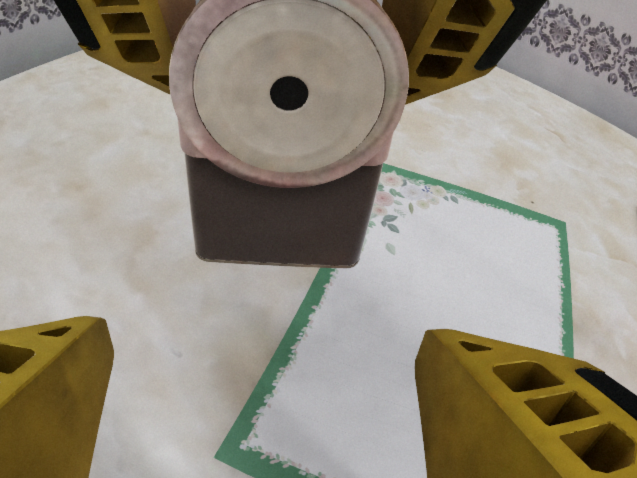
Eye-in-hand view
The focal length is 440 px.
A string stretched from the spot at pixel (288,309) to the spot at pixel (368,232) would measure 8.0 centimetres.
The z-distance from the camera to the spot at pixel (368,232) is 28.8 centimetres.
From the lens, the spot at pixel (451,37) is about 10.5 centimetres away.
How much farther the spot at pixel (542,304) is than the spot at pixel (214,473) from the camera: 8.3 centimetres.
